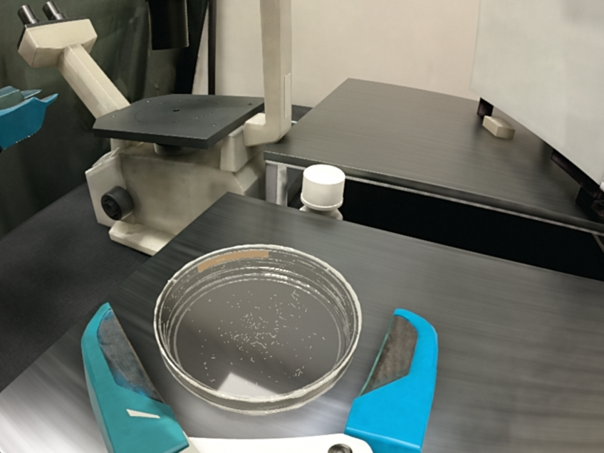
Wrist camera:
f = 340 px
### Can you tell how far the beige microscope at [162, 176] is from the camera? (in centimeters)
41.2 cm.

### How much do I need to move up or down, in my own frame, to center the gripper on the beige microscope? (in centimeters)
1.8 cm up.

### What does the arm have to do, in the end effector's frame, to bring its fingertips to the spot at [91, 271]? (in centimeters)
23.2 cm left, then 10.5 cm down, then 22.5 cm forward.

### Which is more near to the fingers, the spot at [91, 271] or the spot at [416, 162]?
The spot at [416, 162].

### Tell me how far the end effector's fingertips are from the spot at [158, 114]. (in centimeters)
31.4 cm.

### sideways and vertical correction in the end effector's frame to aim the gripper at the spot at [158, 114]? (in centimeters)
13.0 cm left, then 9.5 cm up.

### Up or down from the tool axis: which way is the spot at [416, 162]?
Up.

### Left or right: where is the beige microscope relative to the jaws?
Left.

